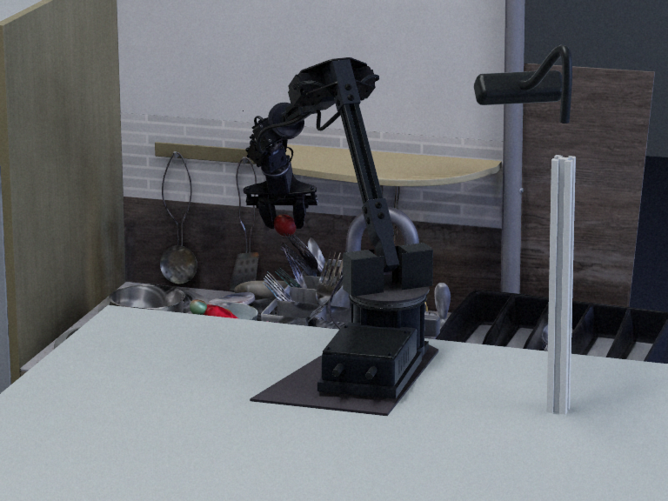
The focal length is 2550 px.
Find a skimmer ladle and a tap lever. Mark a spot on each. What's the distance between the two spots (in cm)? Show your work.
Skimmer ladle: pixel (176, 257), depth ≈ 386.2 cm
Tap lever: pixel (444, 290), depth ≈ 360.5 cm
Gap across the image ≈ 39.7 cm
Depth gap = 386.2 − 360.5 = 25.7 cm
Total distance = √(gap across the image² + depth gap²) = √(39.7² + 25.7²) = 47.3 cm
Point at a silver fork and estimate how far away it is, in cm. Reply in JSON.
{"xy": [323, 293], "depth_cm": 348.8}
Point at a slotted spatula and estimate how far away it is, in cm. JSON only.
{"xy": [243, 262], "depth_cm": 382.7}
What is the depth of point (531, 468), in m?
2.813
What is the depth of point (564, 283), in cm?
291.8
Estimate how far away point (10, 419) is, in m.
2.963
